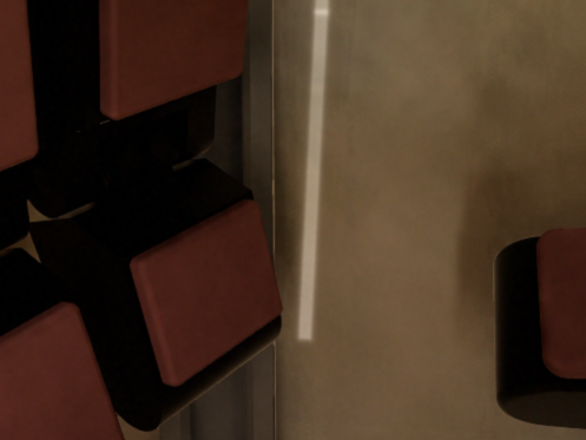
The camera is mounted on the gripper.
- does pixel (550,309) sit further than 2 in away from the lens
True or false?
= True
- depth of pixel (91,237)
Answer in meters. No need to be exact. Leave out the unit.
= 0.10
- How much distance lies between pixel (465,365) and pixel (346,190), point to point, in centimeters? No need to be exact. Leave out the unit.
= 5
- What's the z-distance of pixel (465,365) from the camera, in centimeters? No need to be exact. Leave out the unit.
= 18
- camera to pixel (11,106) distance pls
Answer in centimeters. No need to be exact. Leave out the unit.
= 8
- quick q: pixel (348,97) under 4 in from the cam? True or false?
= False
